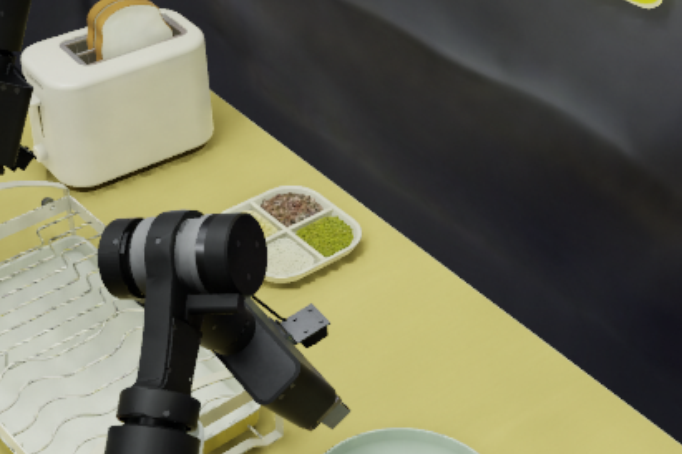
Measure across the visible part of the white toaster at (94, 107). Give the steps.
Real size: about 23.3 cm
Opposite edges: (30, 124), (208, 79)
Size in the image = sqrt((208 - 30)^2 + (124 - 79)^2) = 184 px
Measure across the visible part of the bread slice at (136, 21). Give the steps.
Real size: about 8.8 cm
Opposite edges: (96, 35), (160, 14)
Size in the image = sqrt((160 - 96)^2 + (35 - 14)^2) = 67 px
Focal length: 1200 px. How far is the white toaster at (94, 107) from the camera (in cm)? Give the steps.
Distance = focal length * real size / size in the image = 1200 * 23.3 / 184 = 152.0 cm
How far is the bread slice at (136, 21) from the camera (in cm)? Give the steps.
Distance = focal length * real size / size in the image = 1200 * 8.8 / 67 = 157.6 cm
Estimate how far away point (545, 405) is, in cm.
127.8
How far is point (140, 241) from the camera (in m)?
0.789
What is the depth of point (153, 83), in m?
1.495
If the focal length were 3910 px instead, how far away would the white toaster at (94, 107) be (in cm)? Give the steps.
Distance = focal length * real size / size in the image = 3910 * 23.3 / 184 = 495.1 cm
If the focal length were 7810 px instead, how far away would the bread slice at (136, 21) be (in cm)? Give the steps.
Distance = focal length * real size / size in the image = 7810 * 8.8 / 67 = 1025.8 cm
